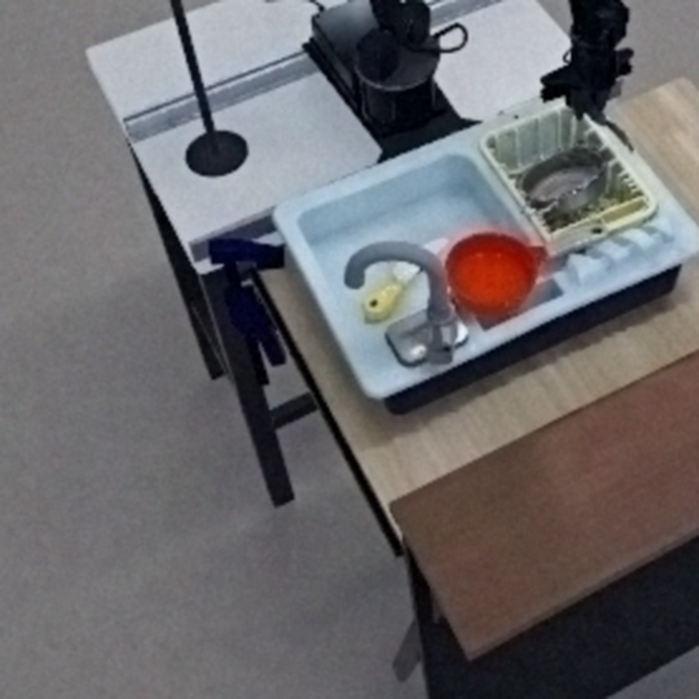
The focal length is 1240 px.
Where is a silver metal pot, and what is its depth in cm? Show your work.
Position in the image: (551, 174)
Opposite edges: (518, 191), (605, 169)
Size in pixels = √((605 - 518)² + (191 - 169)²) = 90 px
Actual size ≈ 9.9 cm
Distance from the camera = focal length · actual size / size in pixels = 1240 · 9.9 / 90 = 136.4 cm
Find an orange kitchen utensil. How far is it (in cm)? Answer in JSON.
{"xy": [481, 277], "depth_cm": 125.8}
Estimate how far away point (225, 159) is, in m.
1.491
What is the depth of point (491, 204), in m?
1.357
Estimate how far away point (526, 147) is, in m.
1.421
